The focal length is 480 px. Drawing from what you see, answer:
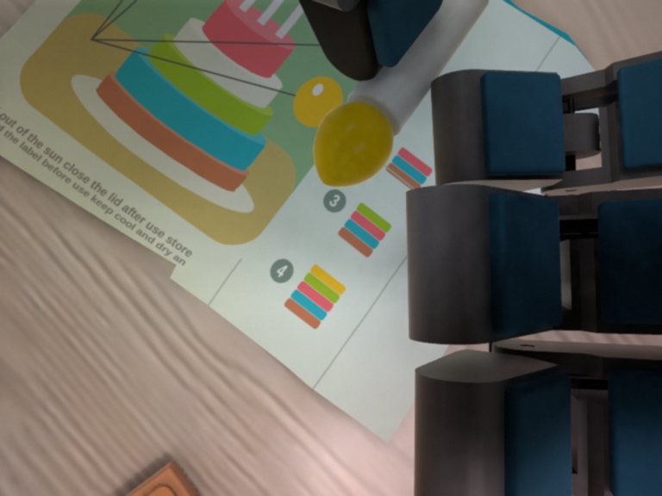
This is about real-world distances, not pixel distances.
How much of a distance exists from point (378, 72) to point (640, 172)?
60mm

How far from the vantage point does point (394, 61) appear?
0.10 m

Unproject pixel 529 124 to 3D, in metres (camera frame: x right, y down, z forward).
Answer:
(0.043, -0.027, 0.102)

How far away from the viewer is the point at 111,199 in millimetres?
204

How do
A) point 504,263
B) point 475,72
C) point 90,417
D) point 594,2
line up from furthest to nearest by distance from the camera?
point 594,2
point 90,417
point 475,72
point 504,263

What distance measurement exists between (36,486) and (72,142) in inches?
5.66

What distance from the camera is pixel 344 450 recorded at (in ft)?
0.69

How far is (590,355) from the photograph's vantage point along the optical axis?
0.09m

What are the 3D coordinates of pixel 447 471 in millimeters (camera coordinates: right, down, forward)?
(17, 32, 68)

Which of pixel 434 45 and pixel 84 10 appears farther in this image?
pixel 84 10

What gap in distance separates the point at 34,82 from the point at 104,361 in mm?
123

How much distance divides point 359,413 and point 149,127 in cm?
15.4

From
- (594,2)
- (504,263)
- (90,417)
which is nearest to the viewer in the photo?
(504,263)

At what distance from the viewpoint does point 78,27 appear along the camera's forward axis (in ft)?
0.68

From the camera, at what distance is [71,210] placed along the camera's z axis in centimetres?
20.6

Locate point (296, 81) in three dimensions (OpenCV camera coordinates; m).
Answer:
(-0.016, -0.075, 0.216)

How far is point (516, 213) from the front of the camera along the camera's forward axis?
7.4 centimetres

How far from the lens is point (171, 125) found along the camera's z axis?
0.683 feet

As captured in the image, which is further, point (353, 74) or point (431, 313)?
point (353, 74)

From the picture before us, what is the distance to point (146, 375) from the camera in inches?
8.01

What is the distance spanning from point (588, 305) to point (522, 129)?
39mm

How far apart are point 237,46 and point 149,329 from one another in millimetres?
130
